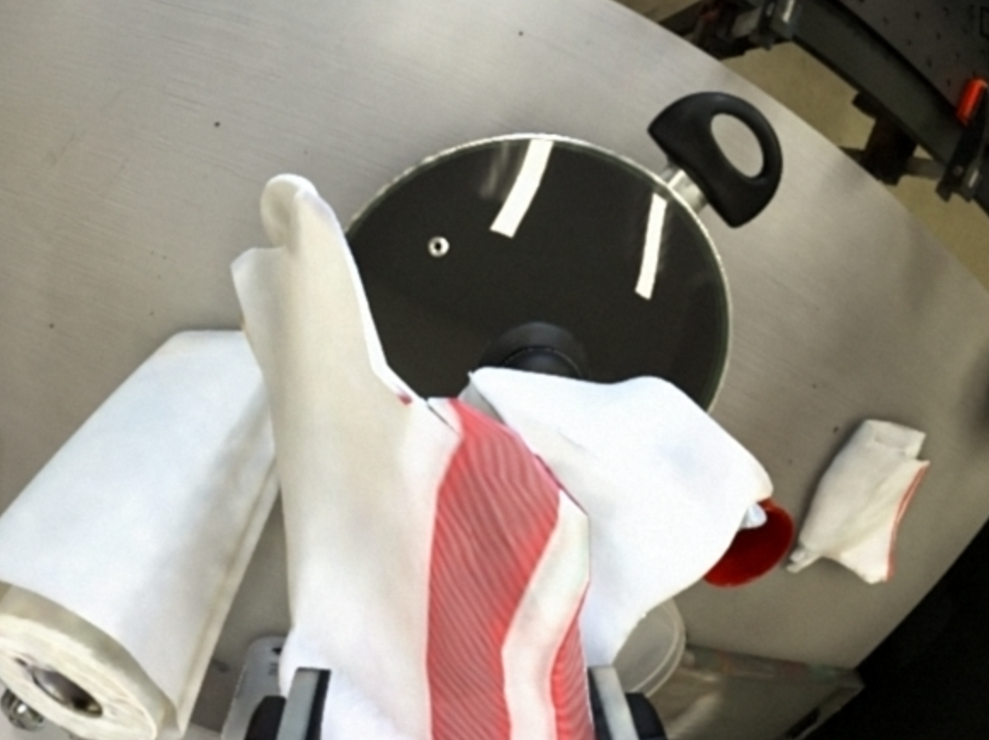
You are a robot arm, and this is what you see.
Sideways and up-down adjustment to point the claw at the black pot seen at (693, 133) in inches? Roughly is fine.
5 to the right and 5 up

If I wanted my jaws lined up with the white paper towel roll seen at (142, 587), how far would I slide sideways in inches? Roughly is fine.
5 to the left

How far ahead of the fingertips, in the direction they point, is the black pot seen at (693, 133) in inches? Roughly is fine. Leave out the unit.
8

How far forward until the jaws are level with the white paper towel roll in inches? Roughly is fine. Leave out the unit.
4

